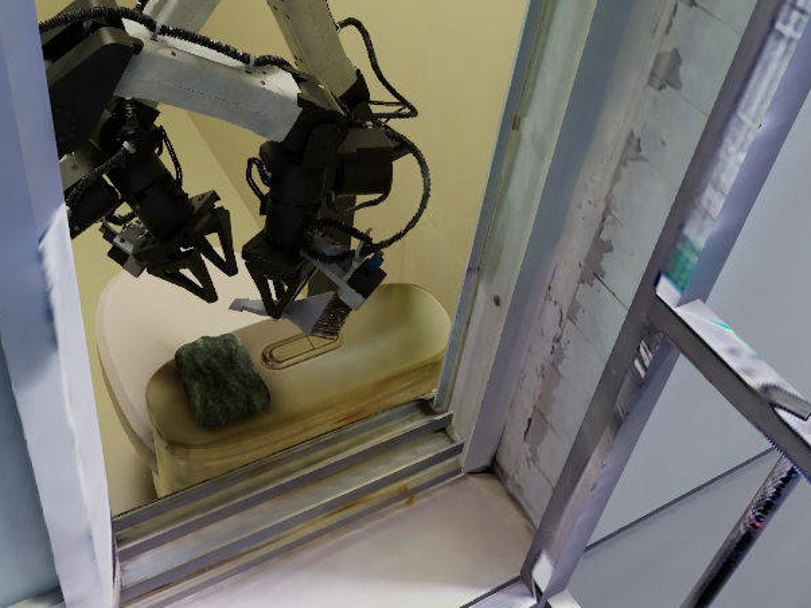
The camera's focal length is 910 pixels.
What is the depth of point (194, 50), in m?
0.82
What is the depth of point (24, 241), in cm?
46.9
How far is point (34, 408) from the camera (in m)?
0.55
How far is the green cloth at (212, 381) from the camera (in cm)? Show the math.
Actual span ≈ 9.1 cm
Opposite edges: (186, 394), (254, 363)
Apparent span = √((254 − 186)² + (394 − 363)²) = 75 px
Depth = focal length × actual span / apparent span = 910 × 9.1 / 75 = 110.4 cm
